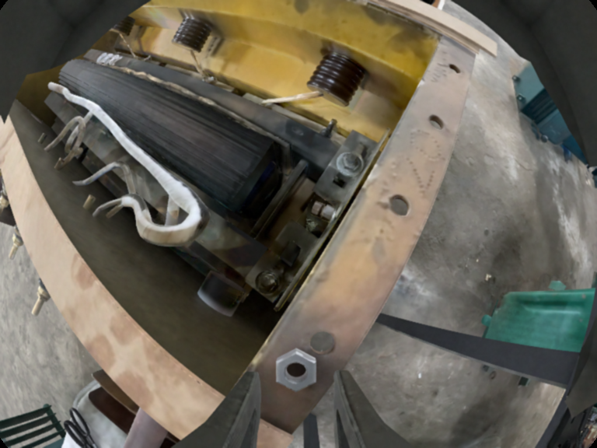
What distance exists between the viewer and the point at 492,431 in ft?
2.657

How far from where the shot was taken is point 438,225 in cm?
110.8

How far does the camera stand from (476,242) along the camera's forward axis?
108.3 cm

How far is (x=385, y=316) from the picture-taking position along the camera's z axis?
91.1 cm

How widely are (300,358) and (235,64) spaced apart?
1.754 ft

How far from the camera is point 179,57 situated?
47.2 centimetres

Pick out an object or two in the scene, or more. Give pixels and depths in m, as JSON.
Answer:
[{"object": "steel nut", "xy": [284, 362], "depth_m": 0.098}, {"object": "big brown bushing", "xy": [343, 85], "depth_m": 0.308}, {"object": "black ribbed cylinder", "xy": [221, 187], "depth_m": 0.279}]

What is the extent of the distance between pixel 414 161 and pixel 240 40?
472 mm

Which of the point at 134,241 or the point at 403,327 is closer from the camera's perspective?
the point at 134,241

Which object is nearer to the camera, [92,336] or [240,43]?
[92,336]

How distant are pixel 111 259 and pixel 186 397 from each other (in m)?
0.136

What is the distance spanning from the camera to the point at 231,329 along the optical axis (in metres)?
0.230

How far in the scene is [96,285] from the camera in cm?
10.9

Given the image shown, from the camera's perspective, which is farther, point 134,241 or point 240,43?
point 240,43

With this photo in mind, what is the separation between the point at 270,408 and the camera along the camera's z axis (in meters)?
0.099

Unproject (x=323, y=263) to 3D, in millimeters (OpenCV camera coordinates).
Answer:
(12, 18, 118)

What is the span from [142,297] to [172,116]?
24.4 cm

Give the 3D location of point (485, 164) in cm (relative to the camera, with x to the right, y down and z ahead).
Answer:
(110.3, -35.1, 118.2)
